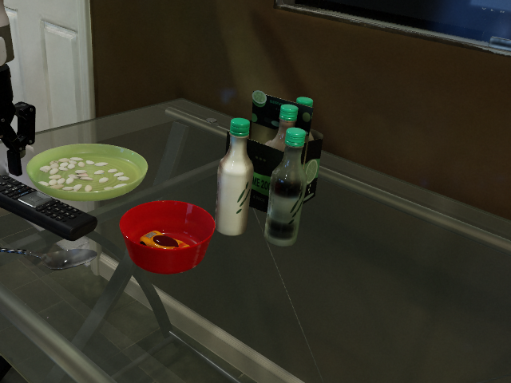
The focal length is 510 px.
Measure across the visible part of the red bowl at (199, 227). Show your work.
True size ≈ 10.5 cm
Edges: (122, 237), (211, 237)
Size in the image = 211 − 122 = 89 px
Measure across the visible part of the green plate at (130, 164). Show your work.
True size ≈ 18.3 cm
Edges: (27, 172), (146, 172)
Size in the image = 146 − 27 = 119 px
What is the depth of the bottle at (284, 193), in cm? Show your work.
True size ≈ 4.8 cm
Edges: (269, 191), (304, 197)
Size in the image = √((304 − 269)² + (197 − 191)²) = 36 px
Depth = focal length × true size / size in the image = 510 × 4.8 / 36 = 68.0 cm
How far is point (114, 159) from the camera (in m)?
0.897
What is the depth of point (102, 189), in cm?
79.5
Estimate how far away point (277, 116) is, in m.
0.782
